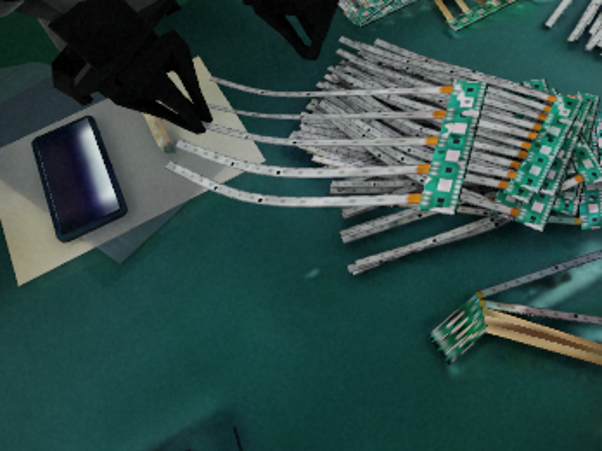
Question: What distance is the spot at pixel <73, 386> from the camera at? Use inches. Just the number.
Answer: 21.6

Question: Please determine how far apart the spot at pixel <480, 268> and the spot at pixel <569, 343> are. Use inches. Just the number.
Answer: 4.1

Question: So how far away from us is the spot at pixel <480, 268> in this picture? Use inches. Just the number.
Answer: 21.7

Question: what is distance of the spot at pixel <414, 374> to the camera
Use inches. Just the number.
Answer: 20.1

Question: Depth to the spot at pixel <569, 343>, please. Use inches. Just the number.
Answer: 19.4

